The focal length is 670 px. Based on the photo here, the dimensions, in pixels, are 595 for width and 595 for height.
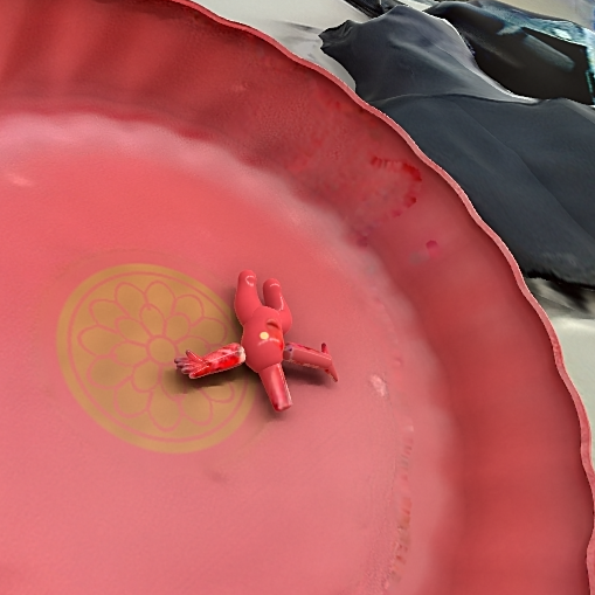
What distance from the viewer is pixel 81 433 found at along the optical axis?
18.0 centimetres

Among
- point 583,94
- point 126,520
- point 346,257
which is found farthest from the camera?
point 583,94

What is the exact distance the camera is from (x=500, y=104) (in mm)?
351

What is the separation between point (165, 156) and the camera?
25.9 cm

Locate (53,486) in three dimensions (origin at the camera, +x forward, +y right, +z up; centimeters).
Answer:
(16.8, -6.3, -4.8)

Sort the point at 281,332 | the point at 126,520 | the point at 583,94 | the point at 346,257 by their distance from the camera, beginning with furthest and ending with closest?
the point at 583,94 > the point at 346,257 > the point at 281,332 > the point at 126,520

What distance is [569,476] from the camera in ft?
0.711

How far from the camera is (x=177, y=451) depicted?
0.192 meters

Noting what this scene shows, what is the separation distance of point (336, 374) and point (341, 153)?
0.096 meters

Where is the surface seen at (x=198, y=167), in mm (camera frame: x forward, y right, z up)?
(265, -41, 52)

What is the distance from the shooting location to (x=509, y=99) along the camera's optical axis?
0.361 metres

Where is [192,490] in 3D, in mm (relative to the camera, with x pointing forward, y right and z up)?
(188, -30, -53)

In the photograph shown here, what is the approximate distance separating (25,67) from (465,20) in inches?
10.89

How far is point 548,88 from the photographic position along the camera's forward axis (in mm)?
393

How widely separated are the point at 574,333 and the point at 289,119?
179 mm

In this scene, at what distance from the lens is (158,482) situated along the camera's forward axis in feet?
0.605

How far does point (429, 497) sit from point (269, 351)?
73 millimetres

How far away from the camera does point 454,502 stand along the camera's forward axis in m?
0.231

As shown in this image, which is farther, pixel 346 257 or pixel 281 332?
pixel 346 257

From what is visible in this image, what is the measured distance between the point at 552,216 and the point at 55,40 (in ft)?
0.804

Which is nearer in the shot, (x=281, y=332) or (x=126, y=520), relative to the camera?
(x=126, y=520)

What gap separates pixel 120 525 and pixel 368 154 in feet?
0.570
